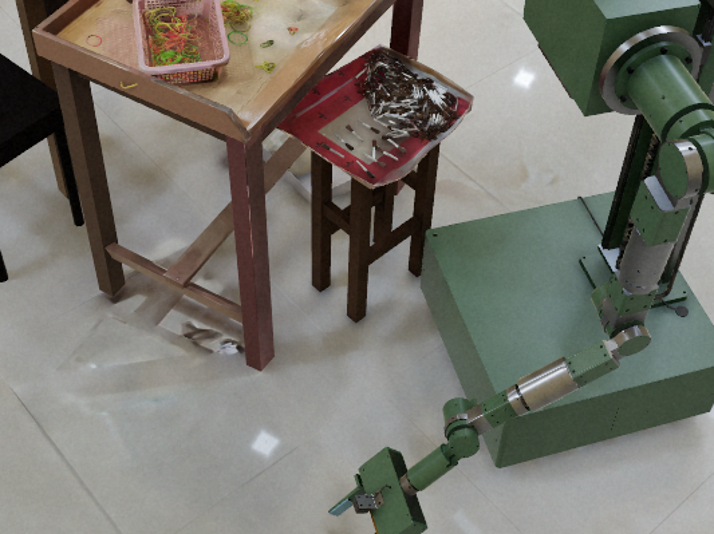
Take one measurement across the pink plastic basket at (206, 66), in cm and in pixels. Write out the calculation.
Actual size ≈ 16.1 cm
Edges: (136, 43), (224, 33)
Apparent size = √((224 - 136)² + (43 - 33)²) = 89 px
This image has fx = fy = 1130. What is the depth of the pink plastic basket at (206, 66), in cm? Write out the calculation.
Distance = focal length × actual size / apparent size = 1130 × 16.1 / 89 = 204.4 cm
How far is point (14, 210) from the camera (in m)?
2.823
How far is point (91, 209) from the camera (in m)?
2.446
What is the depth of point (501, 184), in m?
2.995
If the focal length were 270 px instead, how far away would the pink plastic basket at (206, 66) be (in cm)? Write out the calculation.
Distance = focal length × actual size / apparent size = 270 × 16.1 / 89 = 48.8 cm
